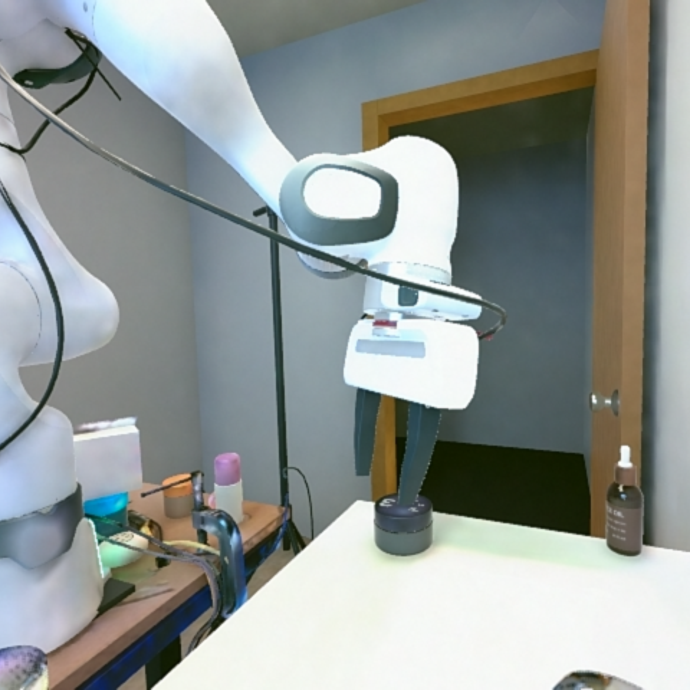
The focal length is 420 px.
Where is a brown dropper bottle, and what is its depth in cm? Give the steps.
Position in the image: (620, 519)
Edge pixels: (623, 554), (625, 485)
Apparent size = sqrt((625 - 623)**2 + (554 - 485)**2) = 69 px
Actual size ~ 7.8 cm
Distance from the camera = focal length * actual size / apparent size = 420 * 7.8 / 69 = 47.5 cm
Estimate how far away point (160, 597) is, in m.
0.51
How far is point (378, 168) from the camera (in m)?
0.40
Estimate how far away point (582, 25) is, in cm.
158.6
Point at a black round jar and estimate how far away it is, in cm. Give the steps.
Position in the image: (401, 548)
Edge pixels: (374, 538), (434, 538)
Apparent size = 434 - 374 = 60 px
Actual size ~ 7.2 cm
Distance from the camera = focal length * actual size / apparent size = 420 * 7.2 / 60 = 50.4 cm
